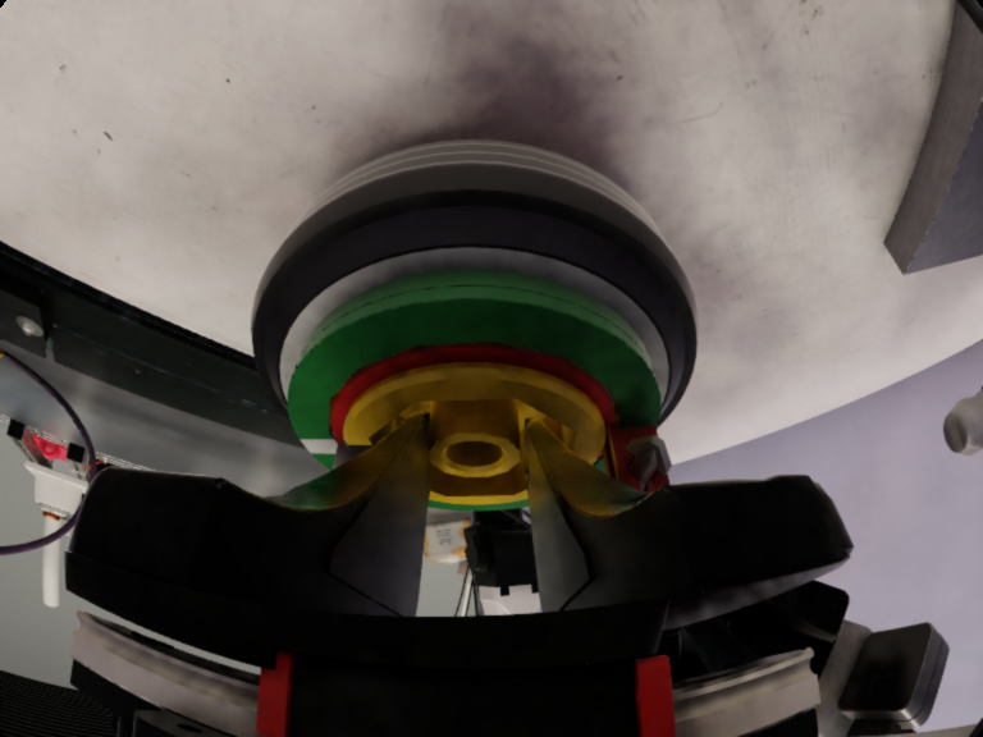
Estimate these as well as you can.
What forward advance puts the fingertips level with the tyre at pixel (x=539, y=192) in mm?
7

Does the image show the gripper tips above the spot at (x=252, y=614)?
yes

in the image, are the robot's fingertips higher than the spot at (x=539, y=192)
no

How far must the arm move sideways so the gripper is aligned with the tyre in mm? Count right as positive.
+17

